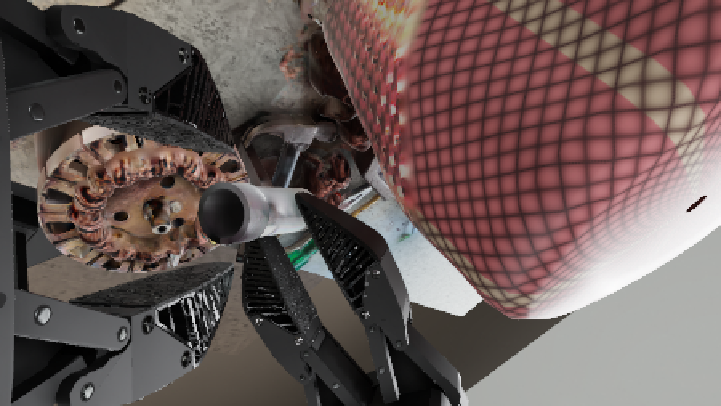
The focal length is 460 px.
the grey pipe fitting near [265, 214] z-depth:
0.21 m.
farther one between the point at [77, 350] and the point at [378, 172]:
The point at [378, 172].
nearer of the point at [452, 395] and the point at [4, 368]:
The point at [4, 368].
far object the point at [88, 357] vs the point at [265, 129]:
The point at [265, 129].
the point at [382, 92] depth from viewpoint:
0.26 m.
